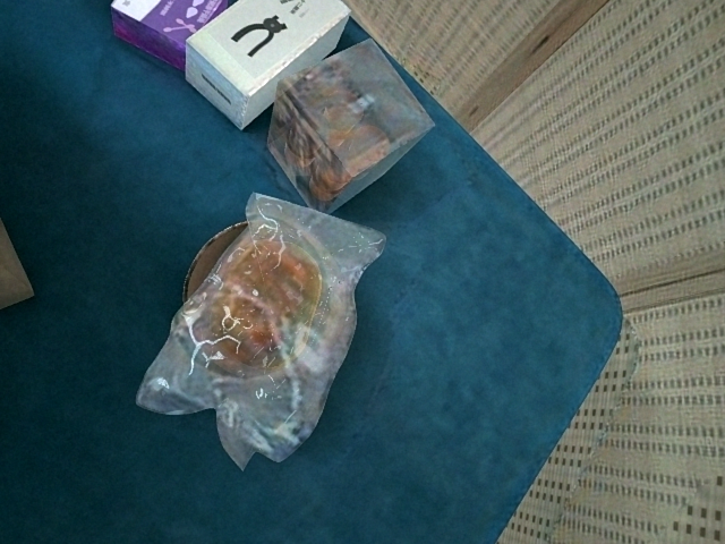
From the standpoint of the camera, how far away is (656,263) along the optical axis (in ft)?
2.768

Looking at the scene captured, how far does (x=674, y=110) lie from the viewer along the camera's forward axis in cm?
79.2

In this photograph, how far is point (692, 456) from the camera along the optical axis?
2.280ft

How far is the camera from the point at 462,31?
1149mm

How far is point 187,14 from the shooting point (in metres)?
0.427

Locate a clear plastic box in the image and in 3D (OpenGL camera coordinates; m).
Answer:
[307,107], at (-0.038, 0.114, -0.369)

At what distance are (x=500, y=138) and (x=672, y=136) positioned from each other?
0.432 meters

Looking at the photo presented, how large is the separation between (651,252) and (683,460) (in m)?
0.320

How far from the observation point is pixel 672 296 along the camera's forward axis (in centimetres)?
80.9

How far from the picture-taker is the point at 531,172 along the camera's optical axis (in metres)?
1.104

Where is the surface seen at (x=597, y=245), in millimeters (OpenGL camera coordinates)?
(421, 48, -959)

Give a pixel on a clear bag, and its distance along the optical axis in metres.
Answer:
(262, 319), 0.345 metres

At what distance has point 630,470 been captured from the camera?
77.8 cm

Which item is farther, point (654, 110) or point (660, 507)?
point (654, 110)

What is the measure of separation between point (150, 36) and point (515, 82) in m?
0.870

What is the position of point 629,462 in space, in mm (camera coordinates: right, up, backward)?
(391, -280, -785)

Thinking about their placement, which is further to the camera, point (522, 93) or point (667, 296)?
point (522, 93)

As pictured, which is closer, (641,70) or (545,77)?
(641,70)

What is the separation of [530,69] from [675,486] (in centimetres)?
78.1
